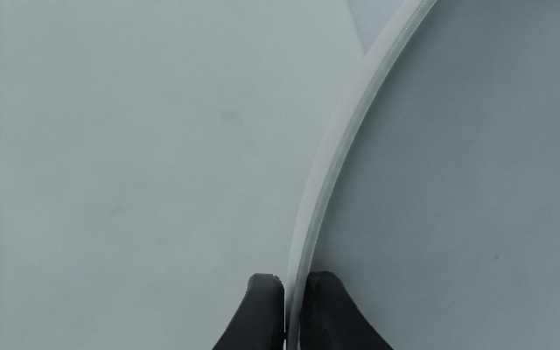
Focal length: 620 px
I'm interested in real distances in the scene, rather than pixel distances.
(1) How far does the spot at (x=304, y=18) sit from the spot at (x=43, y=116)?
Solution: 7.3 inches
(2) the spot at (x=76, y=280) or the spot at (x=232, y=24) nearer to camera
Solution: the spot at (x=76, y=280)
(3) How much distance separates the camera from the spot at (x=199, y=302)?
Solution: 9.0 inches
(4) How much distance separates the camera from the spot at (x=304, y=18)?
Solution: 13.8 inches
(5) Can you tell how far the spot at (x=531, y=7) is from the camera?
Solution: 5.0 inches
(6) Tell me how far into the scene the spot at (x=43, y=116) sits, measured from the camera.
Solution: 8.0 inches
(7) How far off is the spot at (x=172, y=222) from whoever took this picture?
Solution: 9.1 inches
